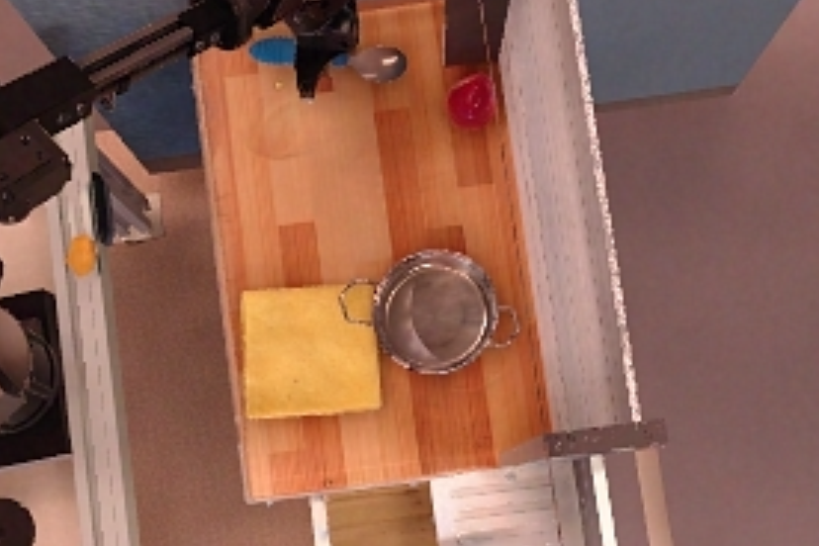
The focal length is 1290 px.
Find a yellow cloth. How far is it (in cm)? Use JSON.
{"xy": [280, 378], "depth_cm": 103.8}
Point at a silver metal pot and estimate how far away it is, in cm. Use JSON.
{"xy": [422, 298], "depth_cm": 104.5}
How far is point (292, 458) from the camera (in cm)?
103.6
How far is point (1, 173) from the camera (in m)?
0.70
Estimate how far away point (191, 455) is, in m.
1.56
